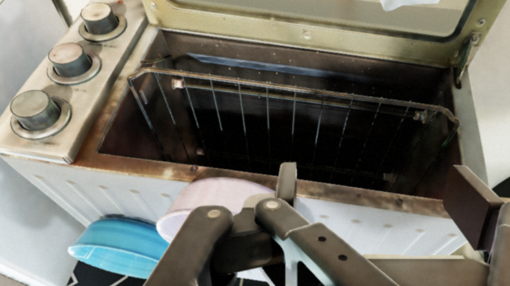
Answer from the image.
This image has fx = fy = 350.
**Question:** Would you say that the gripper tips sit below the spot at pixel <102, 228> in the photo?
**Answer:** no

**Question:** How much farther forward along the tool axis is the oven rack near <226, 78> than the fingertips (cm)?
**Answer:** about 17.7 centimetres

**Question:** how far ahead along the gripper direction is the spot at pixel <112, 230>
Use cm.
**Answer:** about 13.5 centimetres

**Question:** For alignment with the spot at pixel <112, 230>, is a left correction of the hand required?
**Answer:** yes

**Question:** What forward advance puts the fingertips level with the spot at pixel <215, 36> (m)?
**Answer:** about 0.254 metres

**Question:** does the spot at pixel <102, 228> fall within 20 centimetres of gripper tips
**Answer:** no

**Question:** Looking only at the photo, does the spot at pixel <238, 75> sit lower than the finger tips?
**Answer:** no

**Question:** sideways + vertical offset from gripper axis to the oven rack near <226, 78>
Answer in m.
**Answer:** 0.102 metres left, 0.016 metres up

